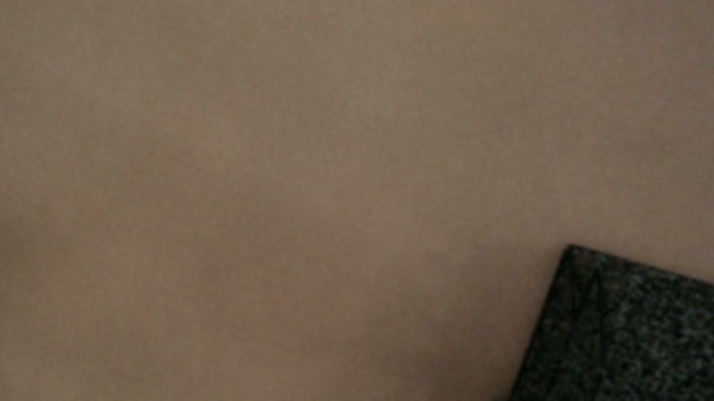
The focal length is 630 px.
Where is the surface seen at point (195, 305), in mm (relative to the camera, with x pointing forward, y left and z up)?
(480, 127, -84)

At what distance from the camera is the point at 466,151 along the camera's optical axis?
0.470 metres

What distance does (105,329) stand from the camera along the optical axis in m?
0.481

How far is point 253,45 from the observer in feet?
1.502

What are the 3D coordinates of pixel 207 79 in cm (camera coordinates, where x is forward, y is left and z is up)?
(46.0, 10.9, 8.5)

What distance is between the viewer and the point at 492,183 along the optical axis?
0.473 m

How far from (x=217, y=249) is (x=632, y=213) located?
312mm

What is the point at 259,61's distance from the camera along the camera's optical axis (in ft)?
1.507

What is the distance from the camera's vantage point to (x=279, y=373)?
19.21 inches

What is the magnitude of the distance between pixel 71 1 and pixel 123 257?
18.6cm

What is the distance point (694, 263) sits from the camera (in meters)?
0.483

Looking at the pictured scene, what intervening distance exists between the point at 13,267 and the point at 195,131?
18.0 cm

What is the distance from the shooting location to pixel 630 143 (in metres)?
0.472

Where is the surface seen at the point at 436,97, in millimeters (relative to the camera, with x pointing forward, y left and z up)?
(465, -55, 72)

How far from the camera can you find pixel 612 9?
0.460 meters

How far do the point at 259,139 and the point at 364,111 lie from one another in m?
0.079

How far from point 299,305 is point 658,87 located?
30.4cm
